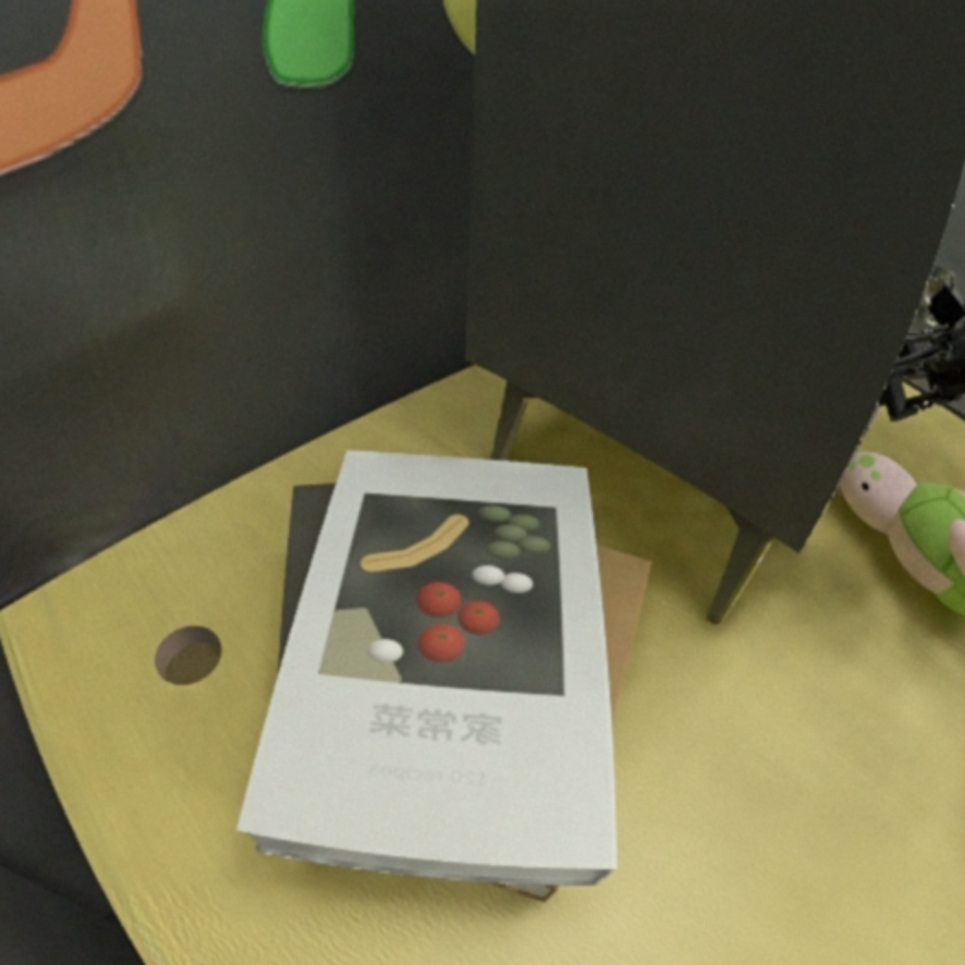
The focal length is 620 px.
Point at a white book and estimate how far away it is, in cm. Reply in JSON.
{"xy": [476, 641], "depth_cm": 31.7}
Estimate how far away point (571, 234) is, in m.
0.37
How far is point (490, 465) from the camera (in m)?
0.42
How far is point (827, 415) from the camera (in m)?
0.30
